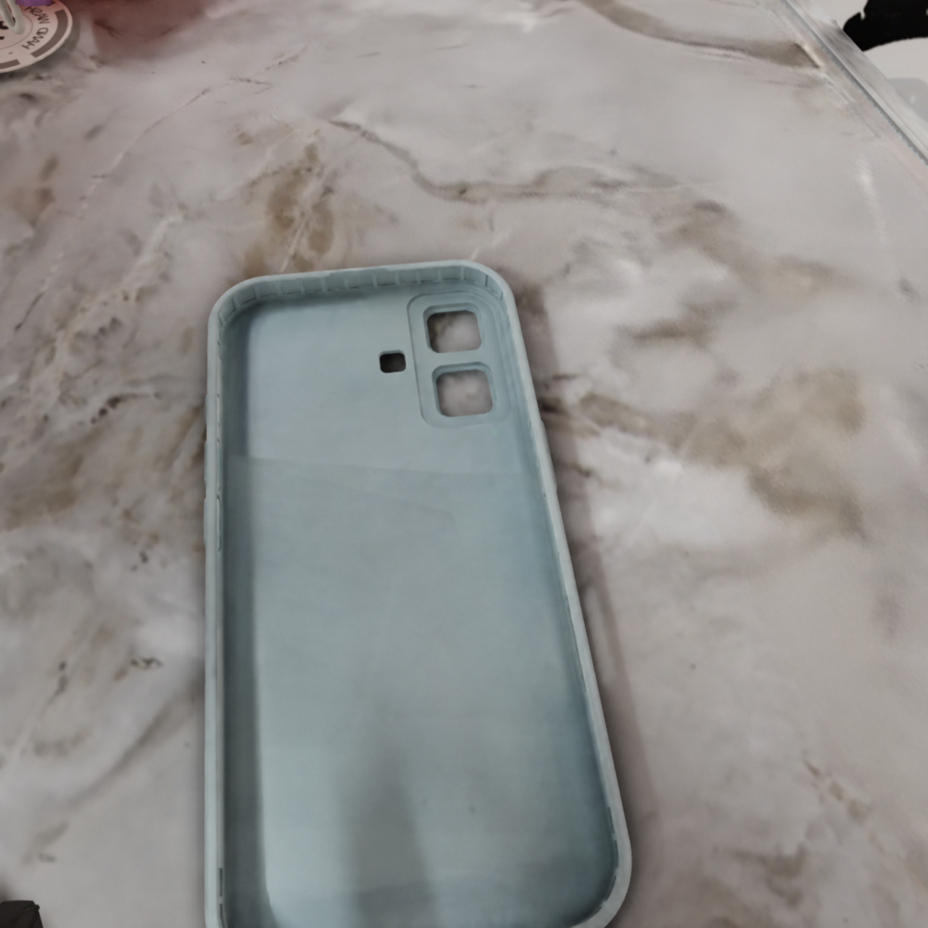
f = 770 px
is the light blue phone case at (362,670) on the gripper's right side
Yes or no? no
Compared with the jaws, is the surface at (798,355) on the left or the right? Right.
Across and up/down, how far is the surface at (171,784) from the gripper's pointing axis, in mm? Go 53 mm to the left and 23 mm down.
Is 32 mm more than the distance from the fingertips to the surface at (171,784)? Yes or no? no
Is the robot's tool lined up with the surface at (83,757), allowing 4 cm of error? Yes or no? no
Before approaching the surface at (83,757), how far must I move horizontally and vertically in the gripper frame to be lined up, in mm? To line the gripper up with the surface at (83,757) in its own frame, it should move 71 mm to the left and 20 mm down.
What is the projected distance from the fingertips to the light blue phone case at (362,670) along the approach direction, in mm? 67 mm more.
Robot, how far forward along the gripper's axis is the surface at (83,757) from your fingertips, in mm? Still 55 mm.
